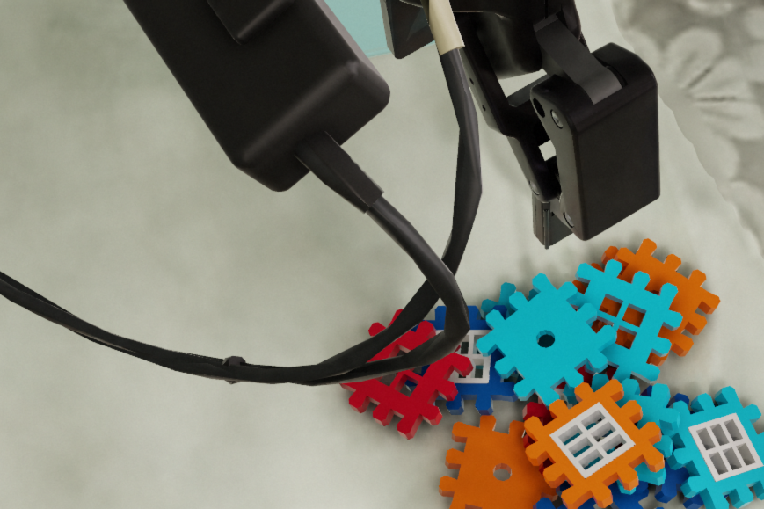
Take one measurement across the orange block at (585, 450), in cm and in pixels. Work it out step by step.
True span ~ 4.8 cm
Edge pixels: (544, 479), (641, 411)
Span in pixels = sqrt((641 - 544)**2 + (479 - 411)**2) = 118 px
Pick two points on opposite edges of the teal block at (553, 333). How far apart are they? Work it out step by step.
True span ~ 4.8 cm
Edge pixels: (502, 378), (590, 303)
Span in pixels = sqrt((590 - 502)**2 + (378 - 303)**2) = 116 px
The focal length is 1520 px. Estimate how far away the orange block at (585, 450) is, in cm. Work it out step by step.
Distance from the camera = focal length * true span / span in pixels = 1520 * 4.8 / 118 = 61.8 cm
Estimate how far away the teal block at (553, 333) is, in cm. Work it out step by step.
Distance from the camera = focal length * true span / span in pixels = 1520 * 4.8 / 116 = 62.9 cm
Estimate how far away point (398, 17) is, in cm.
52.0
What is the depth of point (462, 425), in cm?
63.9
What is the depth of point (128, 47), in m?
0.754
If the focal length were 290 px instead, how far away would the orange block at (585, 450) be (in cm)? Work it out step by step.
Distance from the camera = focal length * true span / span in pixels = 290 * 4.8 / 118 = 11.8 cm
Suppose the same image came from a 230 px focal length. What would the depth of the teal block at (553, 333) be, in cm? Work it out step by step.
Distance from the camera = focal length * true span / span in pixels = 230 * 4.8 / 116 = 9.5 cm
